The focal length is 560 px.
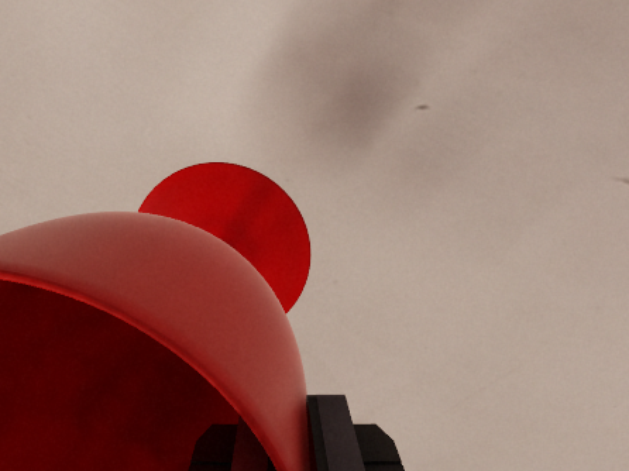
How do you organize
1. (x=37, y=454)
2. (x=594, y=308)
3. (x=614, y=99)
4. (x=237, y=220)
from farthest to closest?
(x=594, y=308)
(x=614, y=99)
(x=237, y=220)
(x=37, y=454)

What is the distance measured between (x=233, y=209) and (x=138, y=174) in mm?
159

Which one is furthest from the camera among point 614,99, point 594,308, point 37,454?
point 594,308

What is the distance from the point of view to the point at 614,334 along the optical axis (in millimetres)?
371

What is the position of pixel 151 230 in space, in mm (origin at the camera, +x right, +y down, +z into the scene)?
(-29, -1, 97)

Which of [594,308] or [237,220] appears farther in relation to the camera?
[594,308]

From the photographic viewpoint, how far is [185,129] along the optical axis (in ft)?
1.087

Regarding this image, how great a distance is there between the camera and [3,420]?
129 mm

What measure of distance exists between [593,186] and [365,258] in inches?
5.30

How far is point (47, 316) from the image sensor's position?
0.463 ft

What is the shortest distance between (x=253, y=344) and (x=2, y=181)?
367 mm

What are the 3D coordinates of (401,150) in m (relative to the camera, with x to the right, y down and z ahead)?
(0.047, -0.048, 0.318)

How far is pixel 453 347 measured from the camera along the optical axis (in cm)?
40.2

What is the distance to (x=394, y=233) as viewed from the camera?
1.155ft

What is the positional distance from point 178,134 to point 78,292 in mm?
287

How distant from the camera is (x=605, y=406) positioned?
411mm

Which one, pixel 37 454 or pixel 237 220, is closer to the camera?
pixel 37 454

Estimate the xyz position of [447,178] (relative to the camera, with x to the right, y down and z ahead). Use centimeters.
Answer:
(7.4, -3.2, 32.4)

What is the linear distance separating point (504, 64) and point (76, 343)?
0.235 meters

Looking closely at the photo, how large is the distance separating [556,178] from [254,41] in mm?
178

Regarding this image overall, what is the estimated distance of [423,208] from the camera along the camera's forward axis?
33.8 centimetres

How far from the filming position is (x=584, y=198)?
31.8 centimetres
